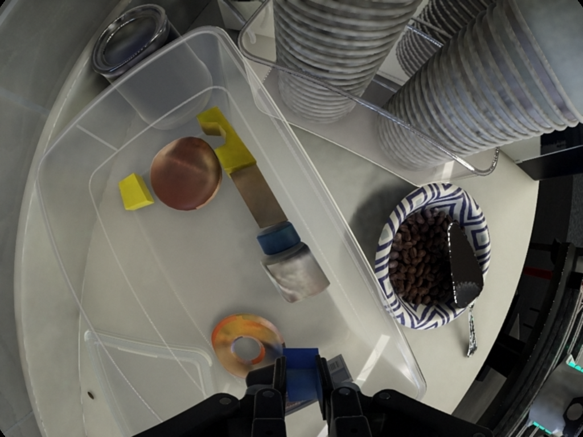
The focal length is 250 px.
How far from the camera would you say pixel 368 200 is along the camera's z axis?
0.25 m

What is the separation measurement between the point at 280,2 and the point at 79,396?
576 millimetres

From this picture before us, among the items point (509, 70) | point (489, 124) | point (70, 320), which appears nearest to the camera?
point (509, 70)

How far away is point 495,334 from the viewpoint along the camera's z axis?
257 mm

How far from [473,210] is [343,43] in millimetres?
216

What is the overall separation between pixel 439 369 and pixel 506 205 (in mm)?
247

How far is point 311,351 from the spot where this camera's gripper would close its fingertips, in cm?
1.4

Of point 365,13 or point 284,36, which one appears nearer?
point 365,13

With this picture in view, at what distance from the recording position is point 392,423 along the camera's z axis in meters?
0.08

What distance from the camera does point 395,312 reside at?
21.2 cm

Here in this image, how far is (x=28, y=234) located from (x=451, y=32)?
1.391ft

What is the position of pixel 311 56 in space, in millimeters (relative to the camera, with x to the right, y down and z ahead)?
(13, -105, 136)

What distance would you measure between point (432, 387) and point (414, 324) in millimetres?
157

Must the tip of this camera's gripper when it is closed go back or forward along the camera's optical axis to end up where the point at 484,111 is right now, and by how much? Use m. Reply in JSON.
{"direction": "back", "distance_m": 0.026}

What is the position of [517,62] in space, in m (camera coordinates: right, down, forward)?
(0.111, -0.077, 0.068)

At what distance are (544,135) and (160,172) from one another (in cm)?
43.2

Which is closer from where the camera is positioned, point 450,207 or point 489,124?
point 489,124

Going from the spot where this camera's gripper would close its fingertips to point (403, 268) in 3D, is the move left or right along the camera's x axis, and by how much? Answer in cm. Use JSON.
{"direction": "right", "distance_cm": 10.8}

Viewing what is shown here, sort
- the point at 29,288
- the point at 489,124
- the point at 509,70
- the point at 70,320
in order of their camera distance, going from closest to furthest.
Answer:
the point at 509,70 < the point at 489,124 < the point at 29,288 < the point at 70,320

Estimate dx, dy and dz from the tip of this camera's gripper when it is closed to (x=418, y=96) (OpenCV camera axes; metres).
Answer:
(0.091, -0.186, 0.021)

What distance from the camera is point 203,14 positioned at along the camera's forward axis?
0.815 ft

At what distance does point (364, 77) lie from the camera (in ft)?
0.52

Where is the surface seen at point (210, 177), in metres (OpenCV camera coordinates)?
(-0.076, -0.039, 0.222)

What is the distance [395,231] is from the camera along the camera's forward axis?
21.3 cm

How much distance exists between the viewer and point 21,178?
0.417 ft

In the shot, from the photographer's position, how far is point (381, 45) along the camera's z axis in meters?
0.12

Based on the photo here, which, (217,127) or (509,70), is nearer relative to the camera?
(509,70)
